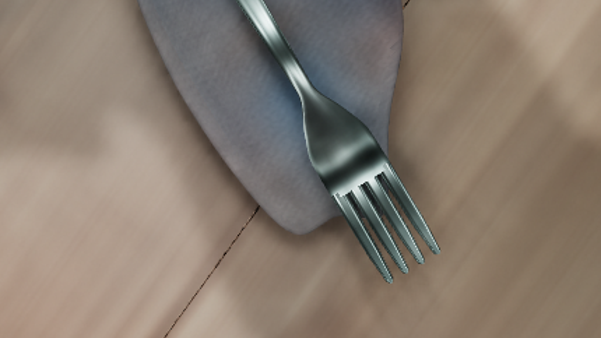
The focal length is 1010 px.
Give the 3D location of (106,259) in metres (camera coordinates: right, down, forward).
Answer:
(-0.074, 0.035, 0.385)

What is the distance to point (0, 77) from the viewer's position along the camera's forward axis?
393 millimetres

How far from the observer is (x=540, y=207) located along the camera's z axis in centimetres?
37.5

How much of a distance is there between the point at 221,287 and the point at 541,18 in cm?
15.7

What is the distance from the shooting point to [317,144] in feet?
1.194

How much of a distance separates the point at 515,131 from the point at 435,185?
0.036 meters

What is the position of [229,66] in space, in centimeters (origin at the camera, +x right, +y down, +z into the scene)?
(-2.5, -3.7, 36.5)

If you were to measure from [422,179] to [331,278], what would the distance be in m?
0.051

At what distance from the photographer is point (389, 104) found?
14.69 inches

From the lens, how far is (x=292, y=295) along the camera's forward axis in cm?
38.0

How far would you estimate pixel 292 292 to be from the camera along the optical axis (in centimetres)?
38.0

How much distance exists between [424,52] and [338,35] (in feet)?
0.117

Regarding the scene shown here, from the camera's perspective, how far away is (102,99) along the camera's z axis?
38.9 cm

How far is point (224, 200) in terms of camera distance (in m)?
0.384
